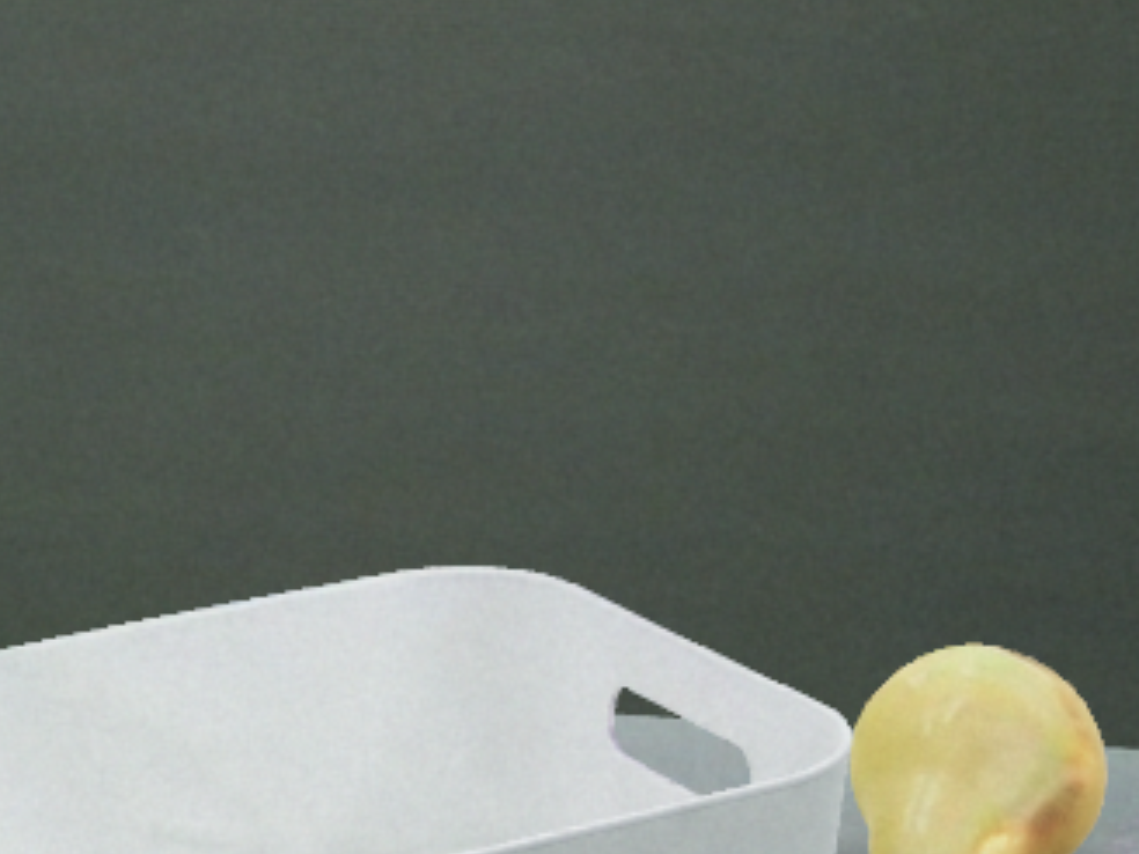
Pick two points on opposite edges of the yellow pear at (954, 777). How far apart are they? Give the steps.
Actual size ~ 7.2 cm
Edge pixels: (861, 808), (1097, 730)
Size in the image = sqrt((1097 - 861)**2 + (808 - 730)**2) = 249 px
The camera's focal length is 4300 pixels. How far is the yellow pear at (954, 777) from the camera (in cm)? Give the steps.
Distance from the camera = focal length * actual size / size in the image = 4300 * 7.2 / 249 = 124.3 cm
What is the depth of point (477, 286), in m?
2.120
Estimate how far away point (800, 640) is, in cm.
214.6
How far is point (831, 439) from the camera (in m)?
2.107
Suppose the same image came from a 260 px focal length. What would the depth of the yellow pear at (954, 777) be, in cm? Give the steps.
Distance from the camera = focal length * actual size / size in the image = 260 * 7.2 / 249 = 7.5 cm
